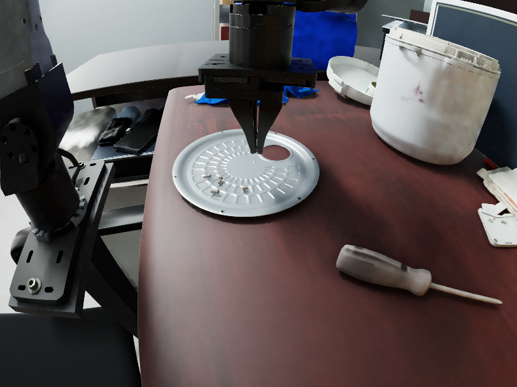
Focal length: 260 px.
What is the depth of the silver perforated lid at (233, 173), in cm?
32.5
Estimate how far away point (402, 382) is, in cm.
12.3
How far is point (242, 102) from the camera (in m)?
0.216
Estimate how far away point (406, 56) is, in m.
0.315
